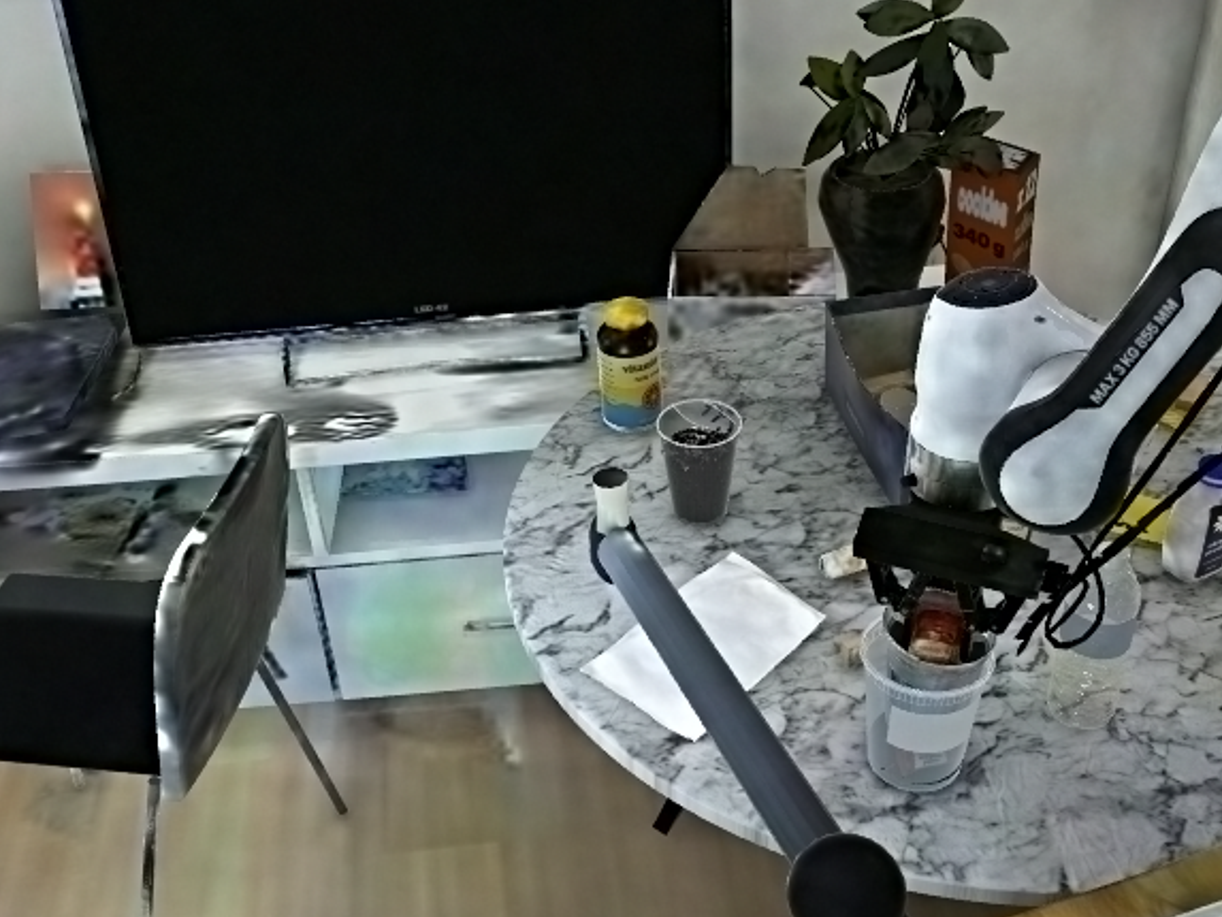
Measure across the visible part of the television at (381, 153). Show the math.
Real size ≈ 94.1 cm
Edge pixels: (94, 177), (731, 126)
Apparent size = √((731 − 94)² + (177 − 126)²) = 639 px
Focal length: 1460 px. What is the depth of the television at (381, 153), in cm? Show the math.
Depth = focal length × real size / apparent size = 1460 × 94.1 / 639 = 215.0 cm
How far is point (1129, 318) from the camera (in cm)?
90.9
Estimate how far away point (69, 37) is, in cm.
203.4
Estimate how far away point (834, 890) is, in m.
0.609
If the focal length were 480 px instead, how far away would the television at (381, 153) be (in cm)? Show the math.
Depth = focal length × real size / apparent size = 480 × 94.1 / 639 = 70.7 cm
